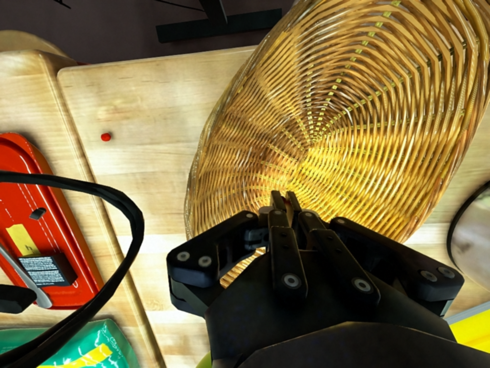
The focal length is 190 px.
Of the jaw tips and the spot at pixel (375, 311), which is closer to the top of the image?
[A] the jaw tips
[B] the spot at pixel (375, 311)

A

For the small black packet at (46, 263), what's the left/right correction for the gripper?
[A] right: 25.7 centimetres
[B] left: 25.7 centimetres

B

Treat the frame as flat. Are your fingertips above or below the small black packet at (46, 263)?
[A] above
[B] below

A

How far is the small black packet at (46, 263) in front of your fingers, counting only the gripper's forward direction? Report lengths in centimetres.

1.3 centimetres

